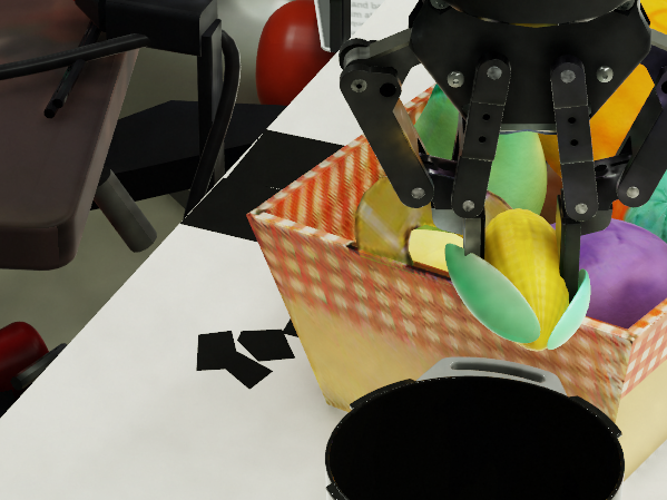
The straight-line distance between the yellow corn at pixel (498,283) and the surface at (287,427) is 0.24 metres.
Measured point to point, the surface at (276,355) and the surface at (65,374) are 0.09 metres apart.
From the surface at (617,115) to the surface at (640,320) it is 0.16 metres.
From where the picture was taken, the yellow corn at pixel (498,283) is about 1.17 metres away.
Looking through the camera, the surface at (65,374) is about 1.43 metres away.
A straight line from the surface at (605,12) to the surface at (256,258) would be 0.42 metres long.
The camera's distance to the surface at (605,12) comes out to 1.11 metres.
